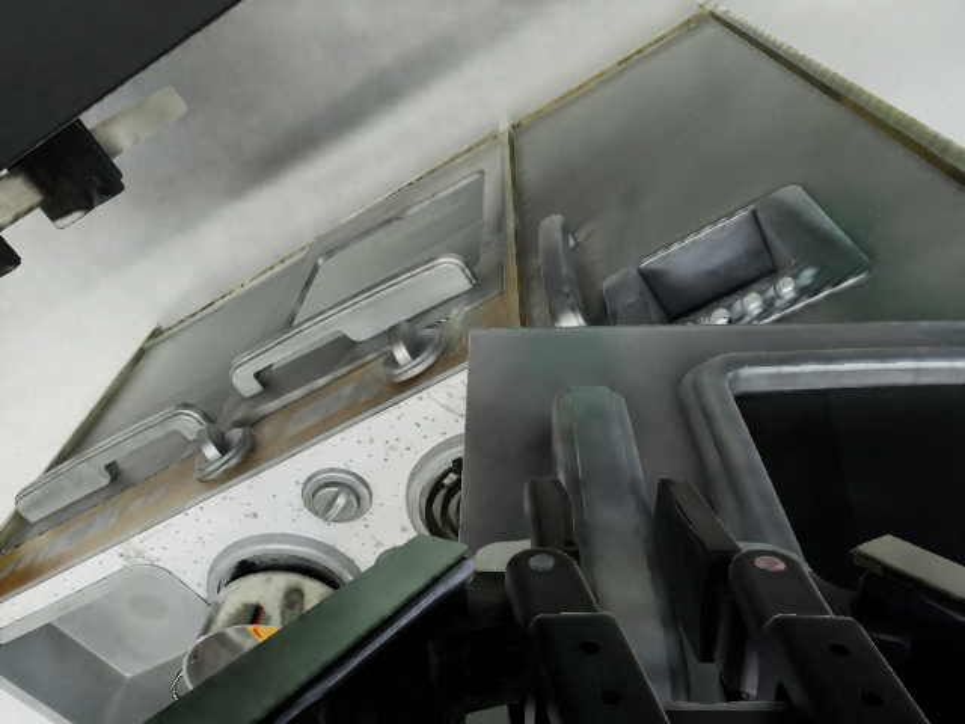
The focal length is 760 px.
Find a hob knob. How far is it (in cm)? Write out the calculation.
Pixel: (346, 500)
Opposite edges: (313, 505), (358, 496)
Span in the image = sqrt((358 - 313)**2 + (505 - 496)**2) = 46 px
Physical span ~ 3.6 cm
Depth = focal length * physical span / span in the image = 760 * 3.6 / 46 = 59.5 cm
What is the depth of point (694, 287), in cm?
50.9
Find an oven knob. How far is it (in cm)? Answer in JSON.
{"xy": [219, 441], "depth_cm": 62.5}
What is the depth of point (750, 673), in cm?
12.3
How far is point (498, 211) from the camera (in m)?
0.746
